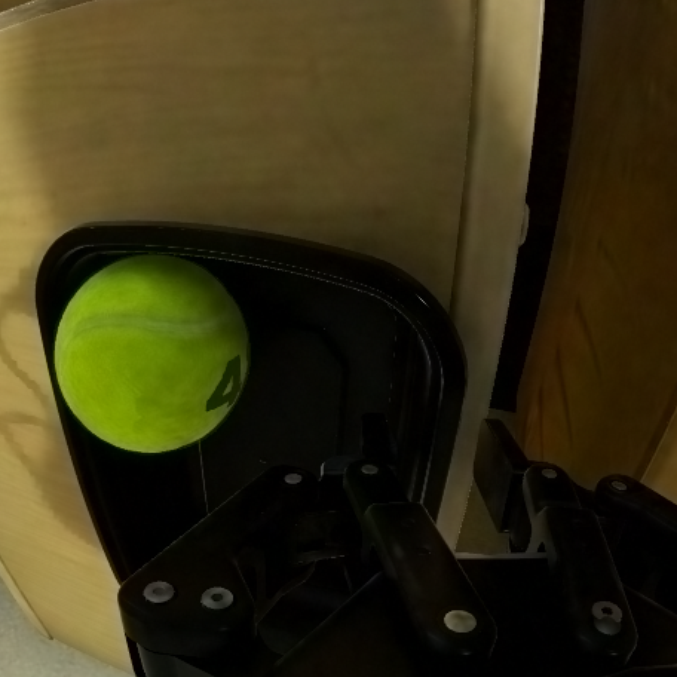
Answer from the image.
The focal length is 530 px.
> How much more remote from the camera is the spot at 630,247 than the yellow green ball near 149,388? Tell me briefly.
About 183 mm.
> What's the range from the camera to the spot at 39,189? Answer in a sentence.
The camera is 198 mm from the spot at 39,189.
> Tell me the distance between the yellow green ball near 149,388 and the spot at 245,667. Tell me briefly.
Around 88 mm, point to point.
